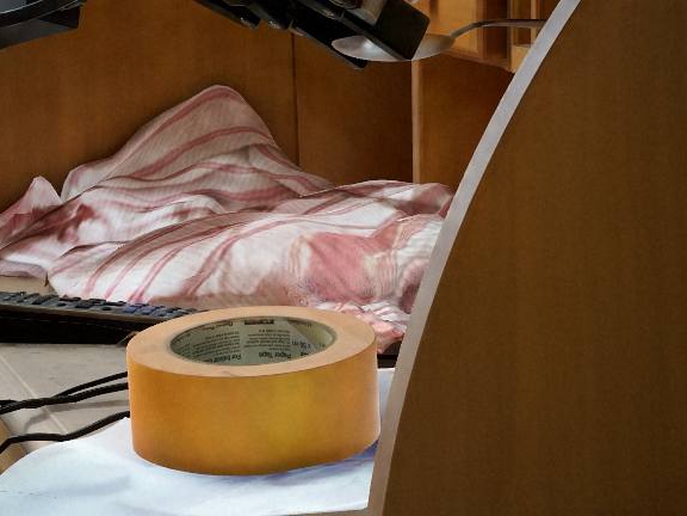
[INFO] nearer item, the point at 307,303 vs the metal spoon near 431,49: the metal spoon near 431,49
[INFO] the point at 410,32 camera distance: 1.24 m
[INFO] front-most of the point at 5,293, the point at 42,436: the point at 42,436
